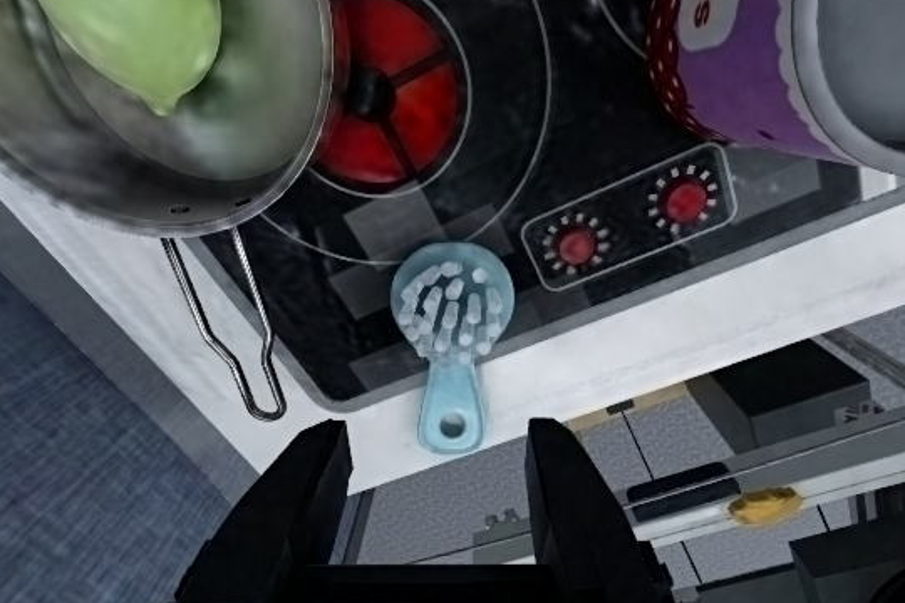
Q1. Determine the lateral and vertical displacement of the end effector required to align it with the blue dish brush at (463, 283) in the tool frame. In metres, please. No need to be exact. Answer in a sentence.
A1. The offset is 0.01 m right and 0.04 m up.

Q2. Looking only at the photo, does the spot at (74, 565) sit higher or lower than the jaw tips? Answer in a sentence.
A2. The spot at (74, 565) is lower in the photo.

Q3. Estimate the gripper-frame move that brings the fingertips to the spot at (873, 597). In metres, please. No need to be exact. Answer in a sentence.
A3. I'd say 0.20 m right, 0.12 m down and 0.01 m forward.

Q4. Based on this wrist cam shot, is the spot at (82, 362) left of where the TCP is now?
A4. yes

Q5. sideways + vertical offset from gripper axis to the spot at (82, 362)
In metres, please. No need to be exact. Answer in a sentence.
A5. To line the gripper up with the spot at (82, 362) in its own frame, it should move 0.19 m left and 0.03 m down.

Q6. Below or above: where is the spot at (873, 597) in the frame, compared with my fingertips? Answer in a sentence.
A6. In the frame, the spot at (873, 597) is below the fingertips.

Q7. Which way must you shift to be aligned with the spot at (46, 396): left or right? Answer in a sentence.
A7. It's left for the spot at (46, 396).

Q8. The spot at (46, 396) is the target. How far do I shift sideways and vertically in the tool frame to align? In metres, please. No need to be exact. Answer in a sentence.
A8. The sideways and vertical offset from the gripper's axis to the spot at (46, 396) is 0.19 m left and 0.04 m down.

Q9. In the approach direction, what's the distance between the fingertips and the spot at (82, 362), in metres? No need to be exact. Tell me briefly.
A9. About 0.08 m along the axis.

